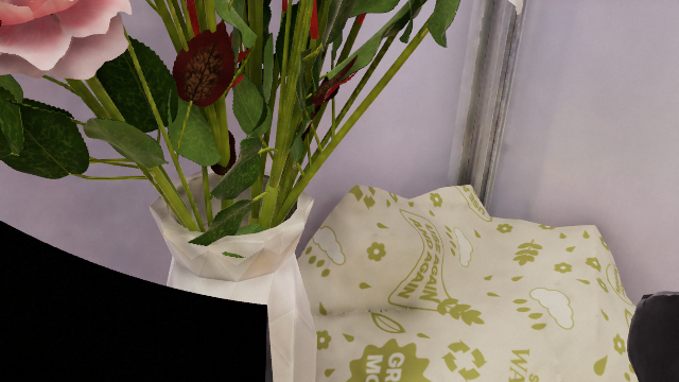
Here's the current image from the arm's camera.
- lens-to-point at (x=425, y=195) distance: 59.2 centimeters
- depth of the point at (x=455, y=243): 56.7 centimeters
- the point at (x=12, y=131)-to-point at (x=493, y=174) depth gap: 44.8 centimeters
- excess range of the point at (x=584, y=139) relative to the point at (x=62, y=352): 57.5 centimeters
- measured depth of the point at (x=373, y=324): 50.9 centimeters
- distance the point at (x=493, y=174) to the point at (x=584, y=139): 9.6 centimeters
